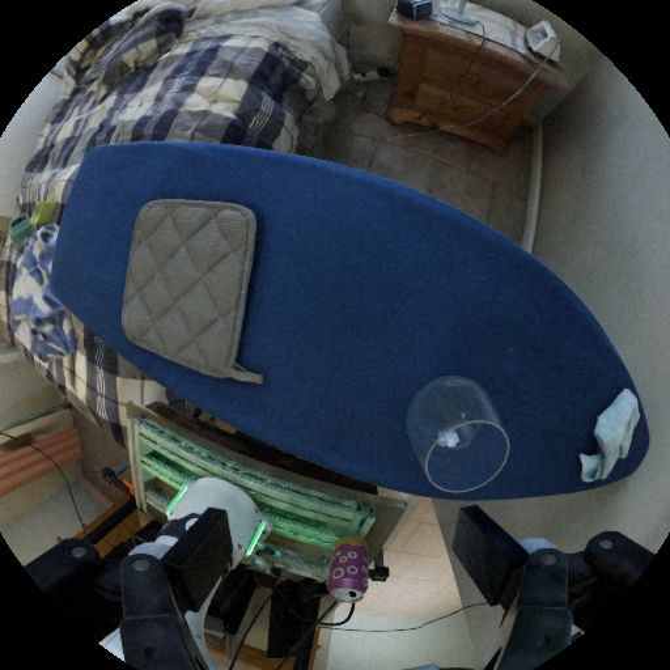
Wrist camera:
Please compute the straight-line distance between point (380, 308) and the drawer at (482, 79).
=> 43.0 inches
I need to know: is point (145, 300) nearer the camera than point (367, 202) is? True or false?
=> false
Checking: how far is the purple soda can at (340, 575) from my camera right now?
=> 11.2 inches
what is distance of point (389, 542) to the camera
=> 50.9 inches
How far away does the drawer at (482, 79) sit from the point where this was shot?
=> 22.0 inches
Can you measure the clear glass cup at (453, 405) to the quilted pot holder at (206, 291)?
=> 11.1 inches
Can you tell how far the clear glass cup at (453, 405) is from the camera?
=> 7.6 inches
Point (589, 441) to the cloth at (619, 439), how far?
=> 2.5 inches
